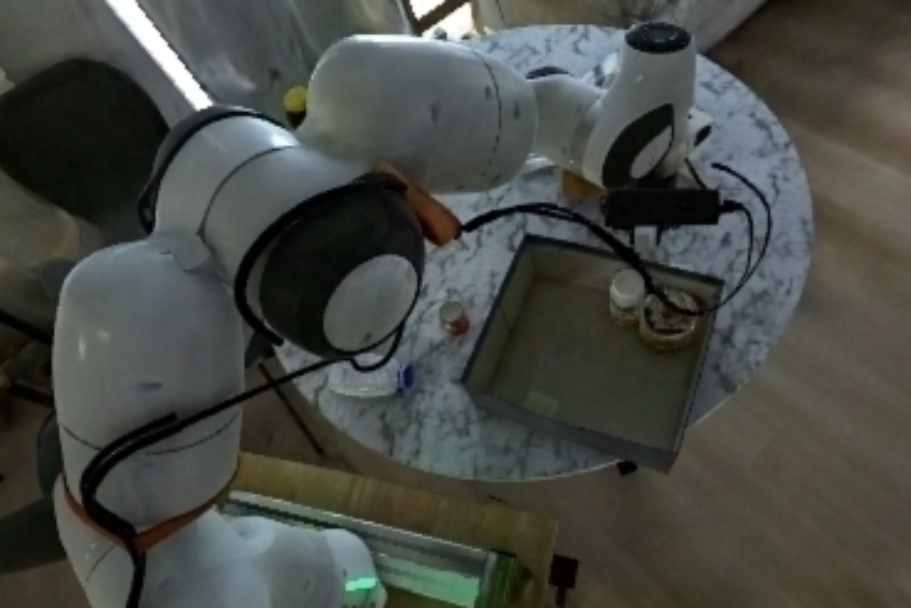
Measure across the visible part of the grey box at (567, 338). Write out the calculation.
Actual size ≈ 33.7 cm
Endpoints: (489, 312), (698, 382)
Size in pixels = √((698 - 489)² + (382 - 312)²) = 220 px
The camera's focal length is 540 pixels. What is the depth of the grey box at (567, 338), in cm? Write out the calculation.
Depth = focal length · actual size / size in pixels = 540 · 33.7 / 220 = 82.7 cm
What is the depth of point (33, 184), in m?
1.572
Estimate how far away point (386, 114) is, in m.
0.330
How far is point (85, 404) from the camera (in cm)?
31.3
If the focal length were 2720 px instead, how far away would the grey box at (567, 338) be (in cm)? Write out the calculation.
Depth = focal length · actual size / size in pixels = 2720 · 33.7 / 220 = 416.7 cm
